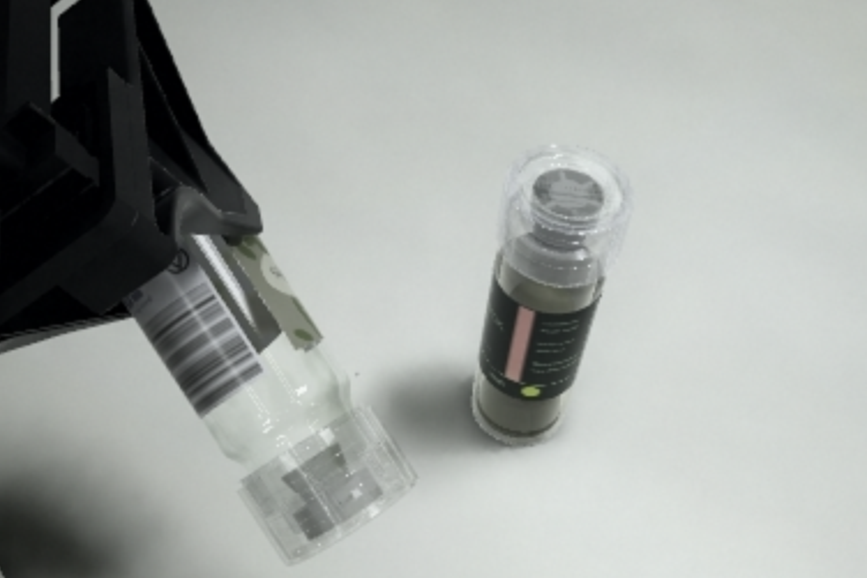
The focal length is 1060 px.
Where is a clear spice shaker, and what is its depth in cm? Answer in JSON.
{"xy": [337, 470], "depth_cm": 29.4}
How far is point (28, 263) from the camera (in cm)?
19.8
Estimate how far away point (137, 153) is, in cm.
20.7
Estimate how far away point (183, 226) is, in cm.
25.8
